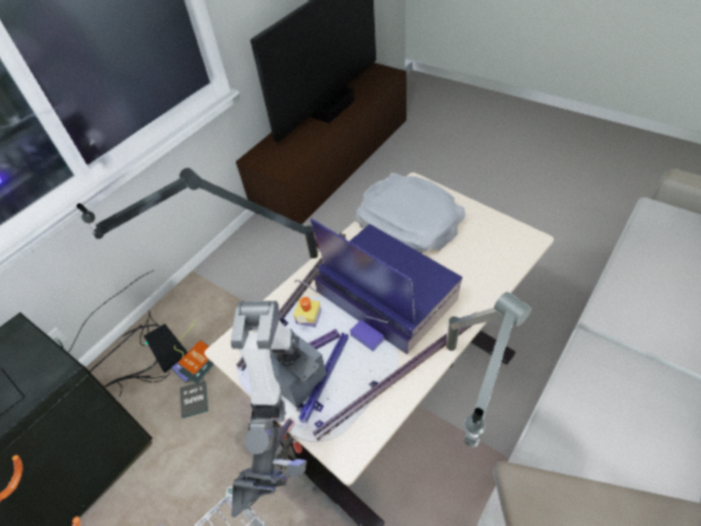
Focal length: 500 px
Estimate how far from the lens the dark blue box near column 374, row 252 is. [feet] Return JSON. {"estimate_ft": 6.0}
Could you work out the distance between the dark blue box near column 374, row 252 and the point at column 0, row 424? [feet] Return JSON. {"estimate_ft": 4.8}
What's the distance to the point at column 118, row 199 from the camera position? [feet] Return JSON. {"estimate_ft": 8.4}
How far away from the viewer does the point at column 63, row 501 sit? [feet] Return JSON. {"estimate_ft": 6.9}
